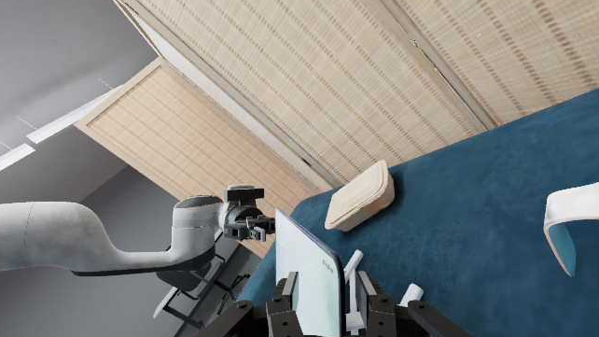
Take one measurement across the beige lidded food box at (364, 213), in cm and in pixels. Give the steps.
Physical size ~ 14.4 cm
Endpoints: (347, 231), (393, 183)
Apparent size = sqrt((393 - 347)**2 + (231 - 183)**2) = 66 px
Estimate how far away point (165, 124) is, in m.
1.077
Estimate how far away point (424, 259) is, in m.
0.298
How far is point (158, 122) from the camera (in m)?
1.067
